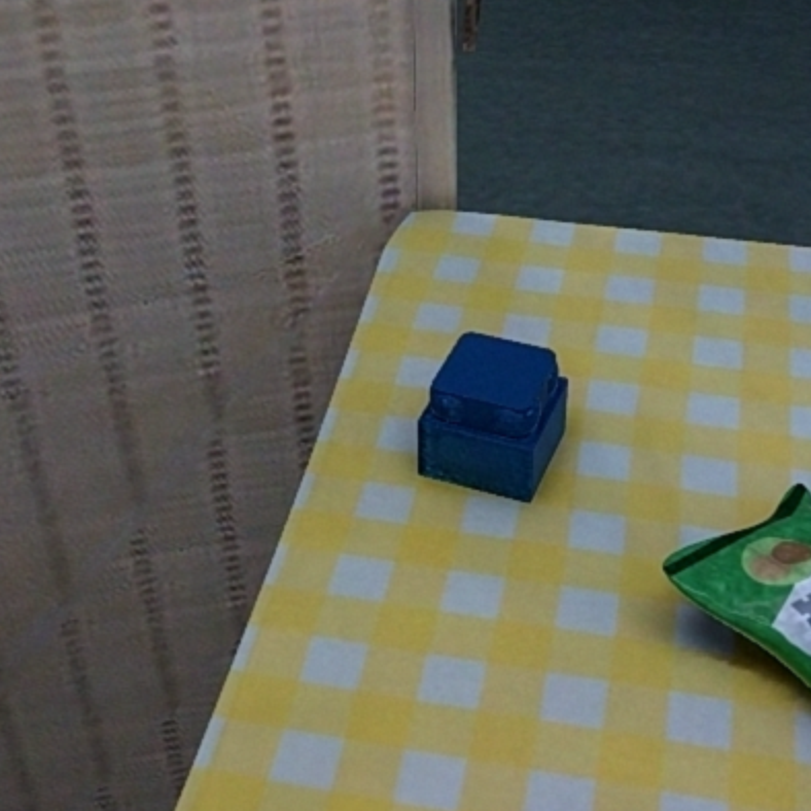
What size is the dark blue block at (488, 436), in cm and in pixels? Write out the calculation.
True size ~ 8.1 cm
Edges: (475, 489), (512, 341)
Size in pixels = sqrt((512 - 475)**2 + (489 - 341)**2) = 153 px
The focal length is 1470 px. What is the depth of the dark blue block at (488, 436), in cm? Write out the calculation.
Depth = focal length * true size / size in pixels = 1470 * 8.1 / 153 = 77.8 cm
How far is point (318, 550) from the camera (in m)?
0.746
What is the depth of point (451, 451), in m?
0.771
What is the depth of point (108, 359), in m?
1.040
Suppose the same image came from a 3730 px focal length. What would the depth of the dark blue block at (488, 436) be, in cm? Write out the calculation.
Depth = focal length * true size / size in pixels = 3730 * 8.1 / 153 = 197.5 cm
